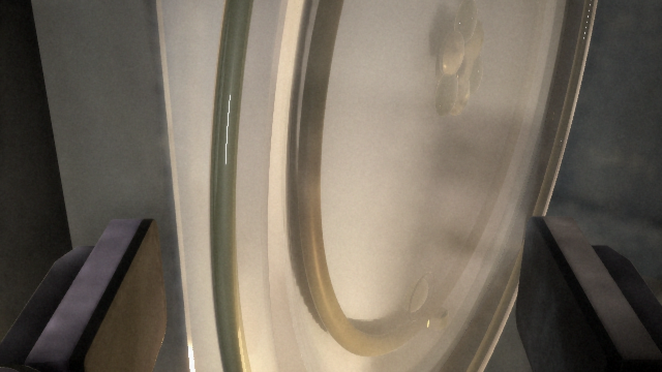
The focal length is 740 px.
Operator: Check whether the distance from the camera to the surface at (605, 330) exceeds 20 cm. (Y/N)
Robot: N.
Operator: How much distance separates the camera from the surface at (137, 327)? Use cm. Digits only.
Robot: 10.5
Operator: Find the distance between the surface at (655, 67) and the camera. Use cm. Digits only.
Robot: 33.5
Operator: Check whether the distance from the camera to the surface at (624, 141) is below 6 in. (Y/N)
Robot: N.
